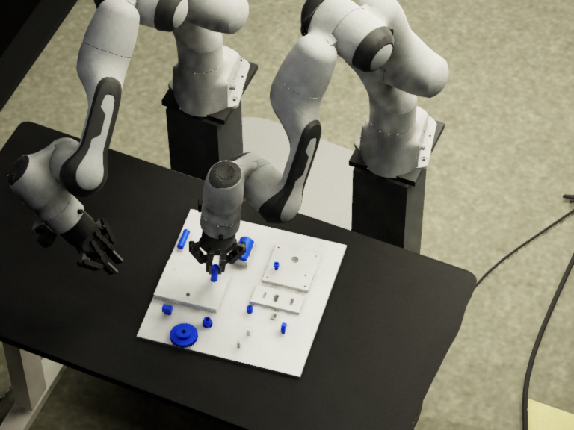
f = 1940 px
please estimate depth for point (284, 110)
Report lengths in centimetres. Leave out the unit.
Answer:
411
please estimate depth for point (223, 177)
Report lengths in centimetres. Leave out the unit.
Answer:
416
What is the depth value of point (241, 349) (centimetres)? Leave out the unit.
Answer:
435
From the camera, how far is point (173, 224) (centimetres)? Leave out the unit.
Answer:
458
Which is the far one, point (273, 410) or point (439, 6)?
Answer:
point (439, 6)
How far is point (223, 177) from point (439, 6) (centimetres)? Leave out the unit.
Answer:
217
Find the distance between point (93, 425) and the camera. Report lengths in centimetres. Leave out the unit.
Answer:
519
